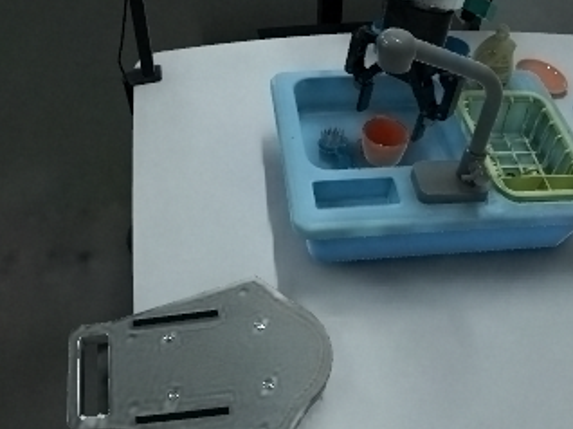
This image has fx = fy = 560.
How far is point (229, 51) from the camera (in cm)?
89.4
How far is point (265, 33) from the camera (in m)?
1.687
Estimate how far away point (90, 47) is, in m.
2.083
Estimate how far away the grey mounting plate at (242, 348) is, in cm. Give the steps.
Actual size: about 27.7 cm
Edges: (68, 374), (333, 359)
Size in the image = sqrt((333 - 68)^2 + (374 - 359)^2) = 265 px
Distance = focal length * actual size / size in the image = 560 * 27.7 / 265 = 58.5 cm
